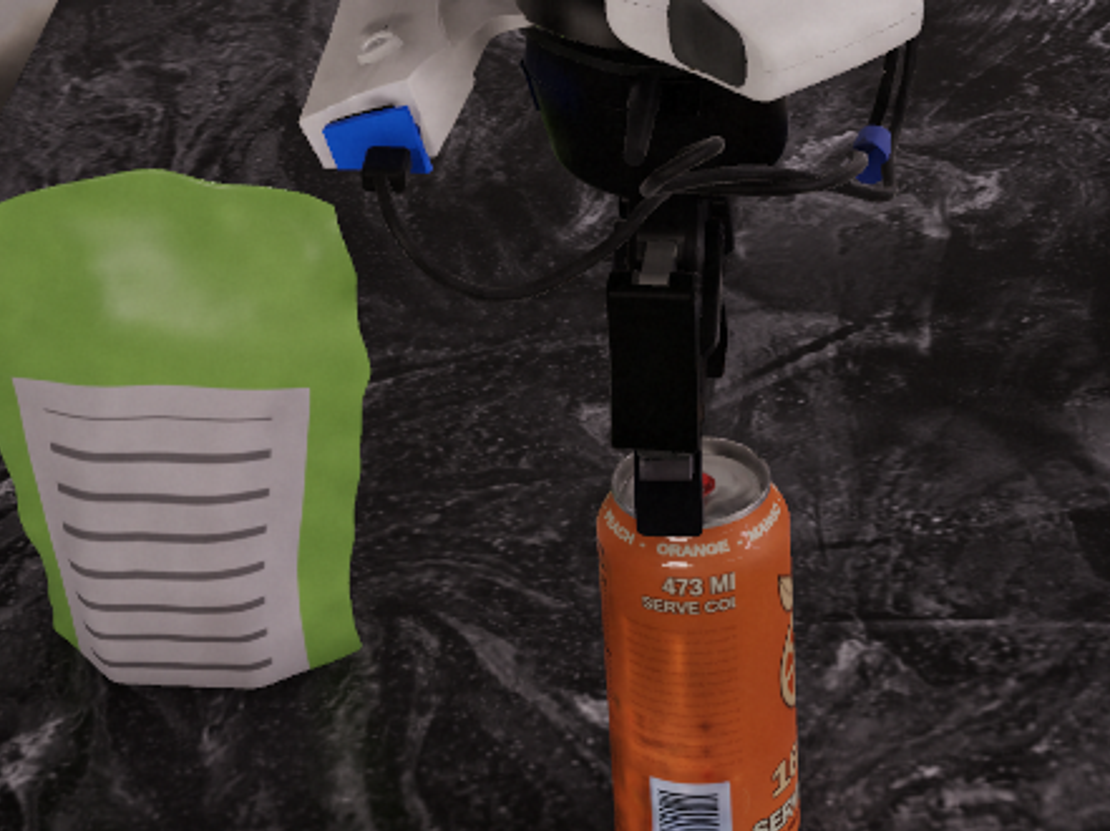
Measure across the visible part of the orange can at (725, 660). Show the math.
Physical span ≈ 6.4 cm
Endpoints: (607, 664), (792, 658)
Apparent span = √((792 - 607)² + (664 - 658)²) = 185 px
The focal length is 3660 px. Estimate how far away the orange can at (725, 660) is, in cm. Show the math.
Depth = focal length × physical span / apparent span = 3660 × 6.4 / 185 = 126.6 cm
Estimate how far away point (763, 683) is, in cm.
125.6
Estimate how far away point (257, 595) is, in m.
1.385
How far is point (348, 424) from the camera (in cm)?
136.0
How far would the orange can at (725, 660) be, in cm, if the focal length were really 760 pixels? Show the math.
Depth = focal length × physical span / apparent span = 760 × 6.4 / 185 = 26.3 cm
